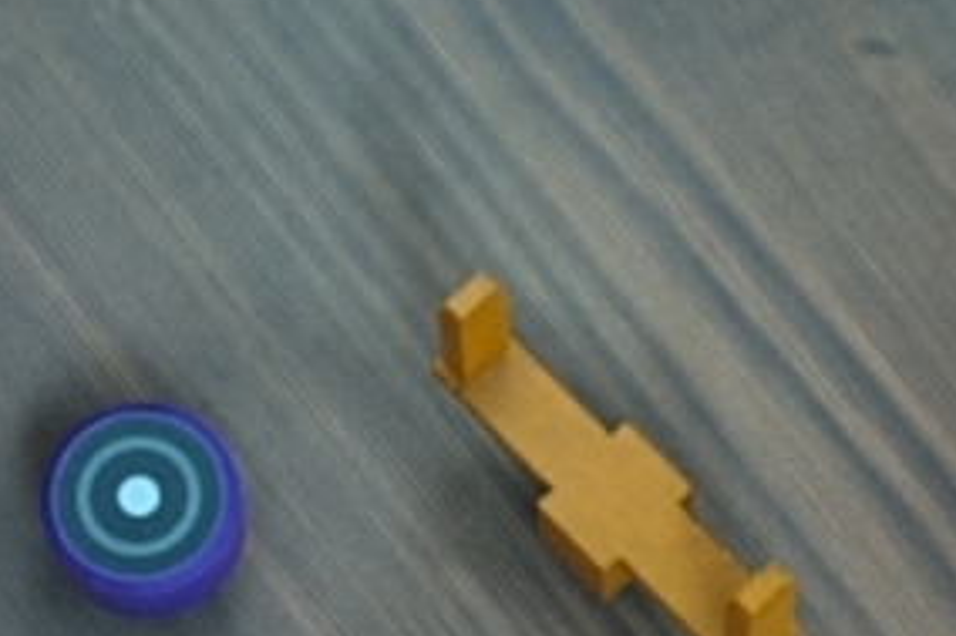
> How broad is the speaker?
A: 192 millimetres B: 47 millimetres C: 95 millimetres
B
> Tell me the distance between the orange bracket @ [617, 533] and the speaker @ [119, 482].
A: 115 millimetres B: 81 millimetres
A
